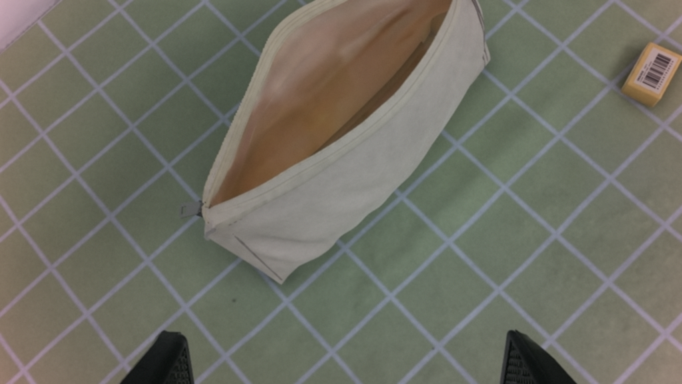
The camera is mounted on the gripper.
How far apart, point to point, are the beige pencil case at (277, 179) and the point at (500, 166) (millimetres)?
162 mm

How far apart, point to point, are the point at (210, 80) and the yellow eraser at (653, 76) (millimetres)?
281 mm

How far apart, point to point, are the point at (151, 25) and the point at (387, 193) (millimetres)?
222 mm

